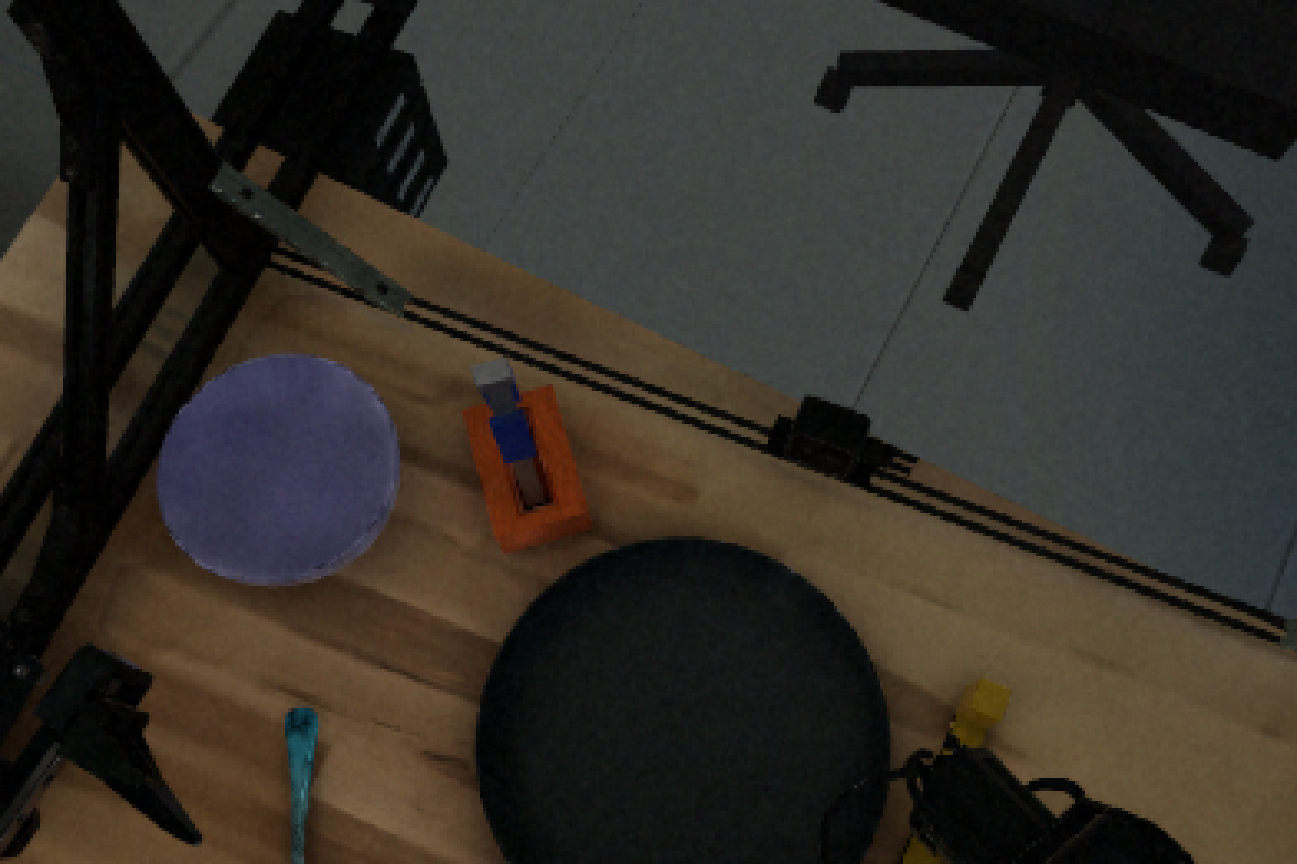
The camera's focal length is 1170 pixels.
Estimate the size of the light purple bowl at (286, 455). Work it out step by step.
Physical span ≈ 14.9 cm
Edge pixels: (155, 470), (399, 470)
Span in the image = 399 - 155 = 244 px
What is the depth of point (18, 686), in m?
0.73
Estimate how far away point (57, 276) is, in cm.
86.1
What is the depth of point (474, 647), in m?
0.76
